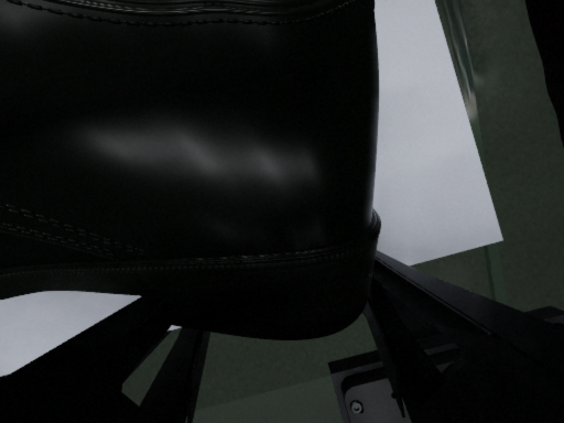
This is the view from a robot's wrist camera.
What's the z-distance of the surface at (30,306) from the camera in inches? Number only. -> 7
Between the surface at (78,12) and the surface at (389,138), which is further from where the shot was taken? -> surface at (389,138)
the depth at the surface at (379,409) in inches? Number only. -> 6
